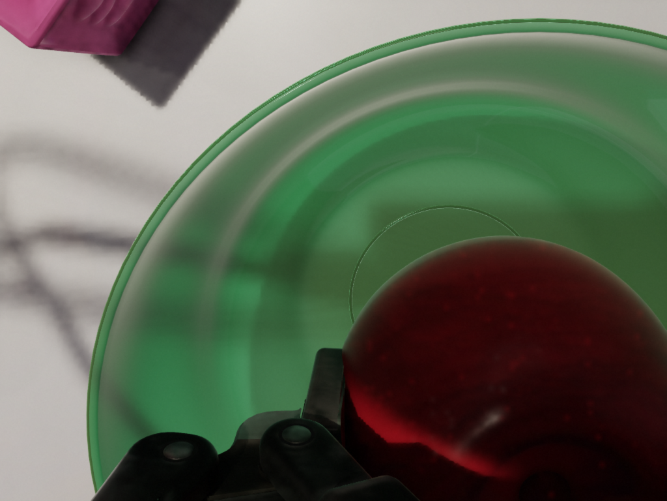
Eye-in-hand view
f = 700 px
How far away from the viewer does pixel (623, 340) sit?
Answer: 122 mm
How far away from the viewer does pixel (380, 387) sit?
Answer: 131 mm
How far away from the viewer does pixel (468, 377) sit?
Answer: 119 mm
How far away from the viewer does pixel (108, 104) sit?
Answer: 196 mm
How far away from the viewer does pixel (604, 459) sit?
Answer: 117 mm
